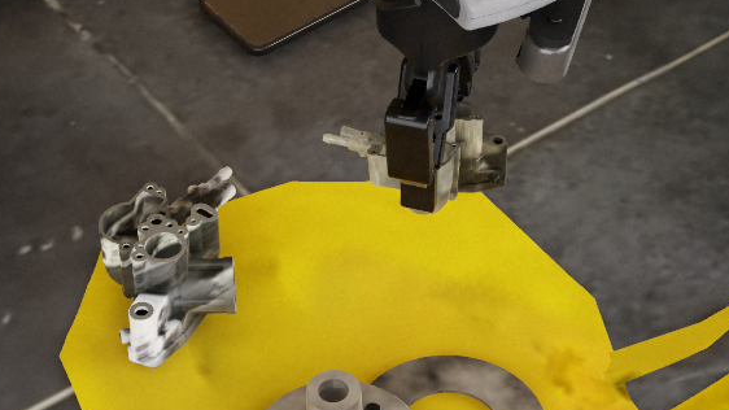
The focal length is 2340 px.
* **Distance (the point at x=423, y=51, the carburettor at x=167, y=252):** 0.7 feet
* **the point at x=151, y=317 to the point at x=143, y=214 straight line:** 0.3 feet
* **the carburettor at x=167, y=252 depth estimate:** 4.8 feet
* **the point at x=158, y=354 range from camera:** 4.8 feet
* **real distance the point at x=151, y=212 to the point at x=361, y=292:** 0.5 feet
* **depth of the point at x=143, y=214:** 5.0 feet
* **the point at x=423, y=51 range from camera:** 4.6 feet
